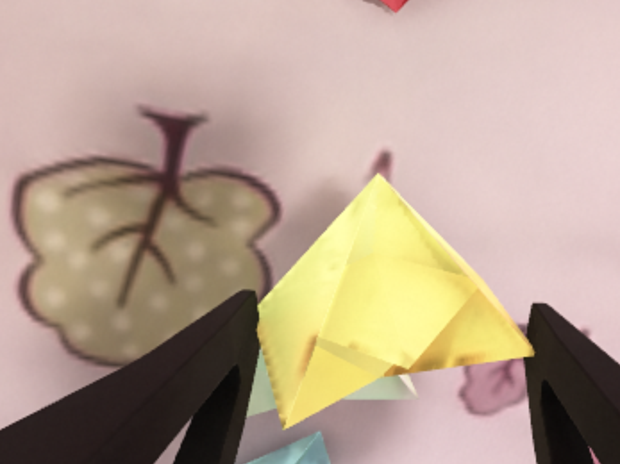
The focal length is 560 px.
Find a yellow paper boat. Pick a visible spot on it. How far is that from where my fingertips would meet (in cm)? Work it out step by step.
Where the fingertips would meet: at (392, 319), depth ≈ 11.5 cm
Yellow paper boat: at (361, 279), depth ≈ 11.6 cm
Forward = object depth - fingertip depth = 11.6 - 11.5 = 0.1 cm
Right of the fingertips ≈ -0.6 cm
Down from the fingertips ≈ -0.8 cm
Total distance = sqrt(forward^2 + right^2 + down^2) = sqrt(0.1^2 + (-0.6)^2 + (-0.8)^2) = 1.0 cm
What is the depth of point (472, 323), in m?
0.12
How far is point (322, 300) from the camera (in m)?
0.10
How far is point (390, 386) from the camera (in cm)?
17.5
